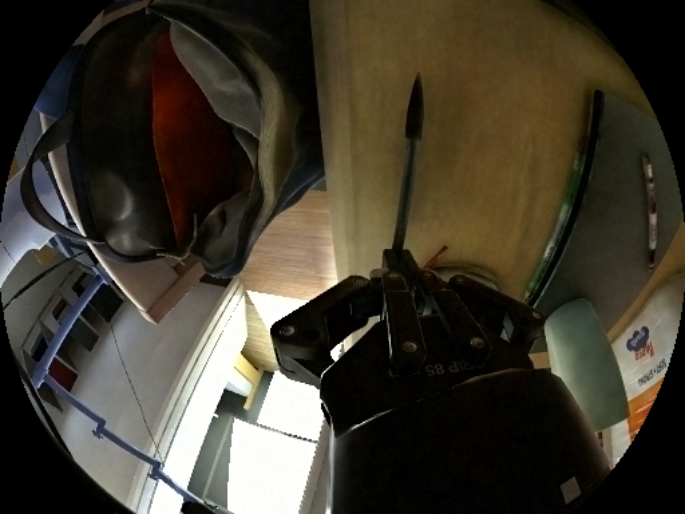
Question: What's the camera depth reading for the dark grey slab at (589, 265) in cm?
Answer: That's 14.4 cm.

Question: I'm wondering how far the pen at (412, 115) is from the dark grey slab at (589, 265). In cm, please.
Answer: Roughly 23.0 cm.

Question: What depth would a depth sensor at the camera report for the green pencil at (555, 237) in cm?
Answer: Roughly 15.3 cm.

